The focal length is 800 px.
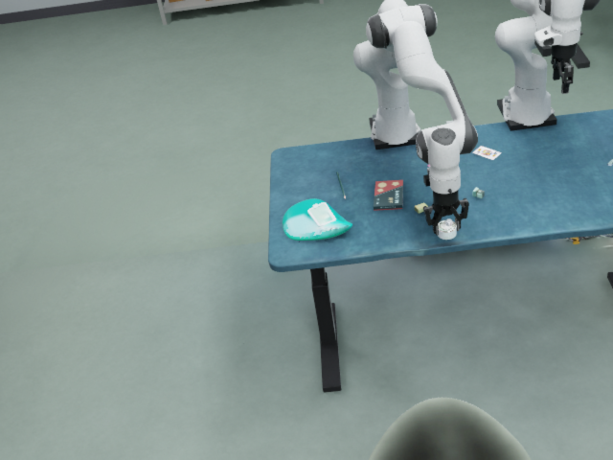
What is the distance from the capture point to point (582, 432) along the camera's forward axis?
2728 millimetres

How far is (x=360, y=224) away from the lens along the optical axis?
2.622 m

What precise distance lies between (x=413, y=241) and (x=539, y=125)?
787mm

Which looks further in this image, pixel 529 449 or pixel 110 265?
pixel 110 265

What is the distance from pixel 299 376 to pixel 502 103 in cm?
131.2

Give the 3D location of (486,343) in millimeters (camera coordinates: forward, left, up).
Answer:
(3105, -698, -441)

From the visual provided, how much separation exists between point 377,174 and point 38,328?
67.17 inches

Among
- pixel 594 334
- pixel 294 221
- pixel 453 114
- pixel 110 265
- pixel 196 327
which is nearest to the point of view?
pixel 453 114

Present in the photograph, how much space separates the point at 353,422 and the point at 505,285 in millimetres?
929

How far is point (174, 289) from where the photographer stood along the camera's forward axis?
360.3 cm

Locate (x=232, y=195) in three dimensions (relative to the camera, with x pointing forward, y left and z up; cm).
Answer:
(413.6, 38.4, 17.6)

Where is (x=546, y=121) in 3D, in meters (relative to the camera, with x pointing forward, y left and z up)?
(2.927, -0.879, 0.398)

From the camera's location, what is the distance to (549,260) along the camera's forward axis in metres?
3.434

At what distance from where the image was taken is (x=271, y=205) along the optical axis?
9.100ft

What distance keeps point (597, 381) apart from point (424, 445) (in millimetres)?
976

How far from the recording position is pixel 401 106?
2.873 m

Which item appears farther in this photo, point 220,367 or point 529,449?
point 220,367

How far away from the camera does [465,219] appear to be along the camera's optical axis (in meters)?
2.571

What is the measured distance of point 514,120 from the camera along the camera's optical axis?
9.678ft

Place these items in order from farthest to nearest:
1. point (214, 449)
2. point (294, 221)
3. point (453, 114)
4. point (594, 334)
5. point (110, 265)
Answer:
point (110, 265) → point (594, 334) → point (214, 449) → point (294, 221) → point (453, 114)

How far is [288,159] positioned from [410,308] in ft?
2.736

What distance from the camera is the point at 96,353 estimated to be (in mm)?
3347

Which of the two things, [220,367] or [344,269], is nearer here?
[220,367]
